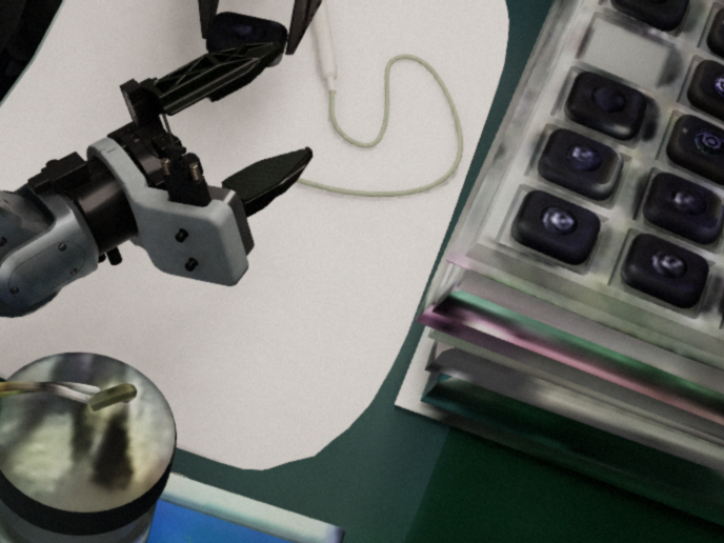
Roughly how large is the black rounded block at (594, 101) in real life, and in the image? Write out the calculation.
True size ≈ 4.9 cm
Edge pixels: (569, 91), (641, 120)
Apparent size = √((641 - 569)² + (120 - 91)²) = 78 px
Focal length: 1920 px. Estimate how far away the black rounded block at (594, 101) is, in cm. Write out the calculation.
Distance from the camera = focal length · true size / apparent size = 1920 · 4.9 / 78 = 120.6 cm
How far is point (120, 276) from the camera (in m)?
1.205
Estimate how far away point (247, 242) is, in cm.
101.6
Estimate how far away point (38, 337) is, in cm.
116.7
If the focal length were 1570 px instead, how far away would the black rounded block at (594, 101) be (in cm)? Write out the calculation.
Distance from the camera = focal length · true size / apparent size = 1570 · 4.9 / 78 = 98.6 cm
